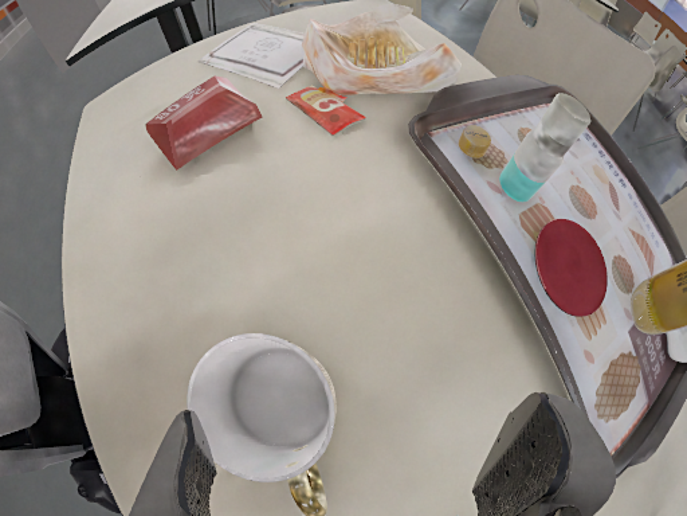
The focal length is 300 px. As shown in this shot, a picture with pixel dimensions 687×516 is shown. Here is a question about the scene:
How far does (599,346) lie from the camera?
18.2cm

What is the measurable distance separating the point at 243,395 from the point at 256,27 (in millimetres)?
503

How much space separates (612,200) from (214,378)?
0.416 meters

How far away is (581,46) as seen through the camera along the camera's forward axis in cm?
31.5

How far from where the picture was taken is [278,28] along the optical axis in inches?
13.91

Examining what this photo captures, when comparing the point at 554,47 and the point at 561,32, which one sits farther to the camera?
the point at 554,47

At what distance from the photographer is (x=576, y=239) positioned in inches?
8.41

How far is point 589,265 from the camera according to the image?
20.5cm

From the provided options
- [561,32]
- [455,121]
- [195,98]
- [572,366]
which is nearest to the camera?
[572,366]

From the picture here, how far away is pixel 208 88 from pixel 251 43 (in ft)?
0.597

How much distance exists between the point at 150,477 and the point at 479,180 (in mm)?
287

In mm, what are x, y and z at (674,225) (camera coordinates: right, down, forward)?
(573, -57, 276)

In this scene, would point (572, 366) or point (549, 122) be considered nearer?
point (549, 122)

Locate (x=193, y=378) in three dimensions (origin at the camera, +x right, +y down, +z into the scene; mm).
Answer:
(-79, 63, 133)

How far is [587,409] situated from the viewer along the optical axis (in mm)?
165

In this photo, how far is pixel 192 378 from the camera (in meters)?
0.133

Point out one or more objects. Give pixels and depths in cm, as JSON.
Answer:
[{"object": "white paper napkin", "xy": [260, 54], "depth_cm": 32.4}, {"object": "small bottle", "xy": [519, 168], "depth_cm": 20.2}, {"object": "dark tray", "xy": [491, 96], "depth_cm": 26.4}, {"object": "small red packet", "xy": [326, 109], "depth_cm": 26.4}, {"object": "food bag", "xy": [317, 58], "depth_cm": 25.4}]

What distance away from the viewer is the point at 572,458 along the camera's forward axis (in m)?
0.040
